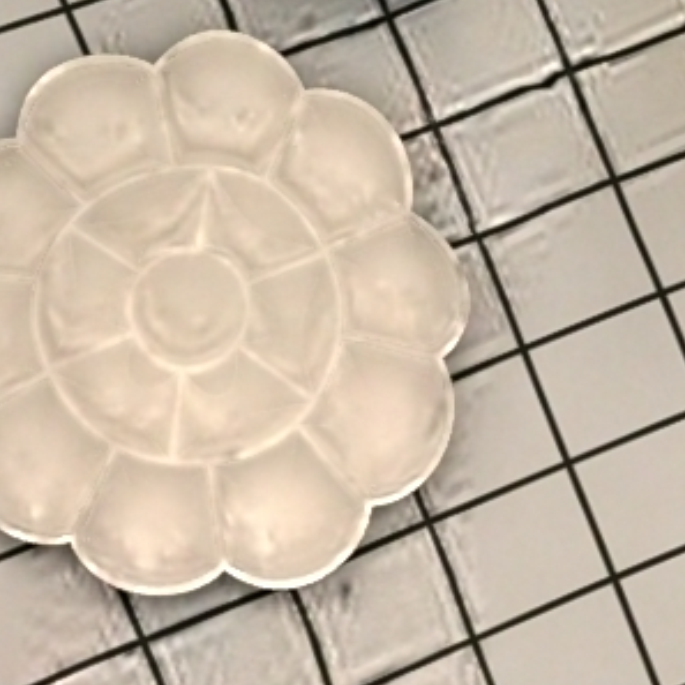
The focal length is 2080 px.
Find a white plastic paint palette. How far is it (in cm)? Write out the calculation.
Pixel: (155, 335)
Endpoints: (60, 64), (313, 581)
Apparent size = √((313 − 60)² + (581 − 64)²) = 576 px
True size ≈ 17.8 cm
Distance from the camera = focal length × true size ÷ apparent size = 2080 × 17.8 ÷ 576 = 64.3 cm
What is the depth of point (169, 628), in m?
0.64
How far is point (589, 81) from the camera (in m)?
0.66
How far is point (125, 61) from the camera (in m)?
0.64
